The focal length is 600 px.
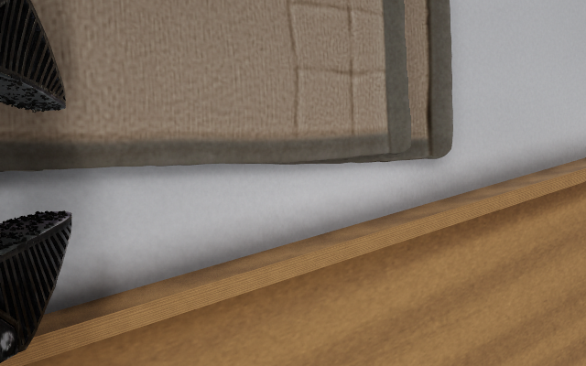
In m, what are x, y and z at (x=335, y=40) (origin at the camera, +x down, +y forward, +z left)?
(-0.067, 0.280, -0.020)

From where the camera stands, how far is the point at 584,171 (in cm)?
36.6

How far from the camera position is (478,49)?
0.35 meters

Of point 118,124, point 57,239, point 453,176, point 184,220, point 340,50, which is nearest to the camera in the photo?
point 57,239

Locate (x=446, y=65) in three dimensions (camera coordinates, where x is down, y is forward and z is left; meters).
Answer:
(-0.064, 0.323, -0.083)

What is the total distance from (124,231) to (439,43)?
0.19 meters

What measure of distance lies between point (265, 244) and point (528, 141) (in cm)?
19.9

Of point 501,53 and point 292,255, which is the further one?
point 501,53

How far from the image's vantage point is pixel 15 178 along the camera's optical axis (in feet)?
0.71

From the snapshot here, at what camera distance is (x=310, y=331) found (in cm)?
27.8

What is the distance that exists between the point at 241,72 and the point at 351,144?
69 mm

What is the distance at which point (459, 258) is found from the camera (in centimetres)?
33.1

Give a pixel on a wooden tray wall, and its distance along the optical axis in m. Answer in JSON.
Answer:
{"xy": [165, 296], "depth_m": 0.222}

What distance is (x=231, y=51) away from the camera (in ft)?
0.81

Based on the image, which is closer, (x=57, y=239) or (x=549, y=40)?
(x=57, y=239)

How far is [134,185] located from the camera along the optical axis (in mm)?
239

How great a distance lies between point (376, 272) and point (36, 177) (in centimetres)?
16.5

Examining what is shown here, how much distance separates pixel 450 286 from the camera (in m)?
0.33
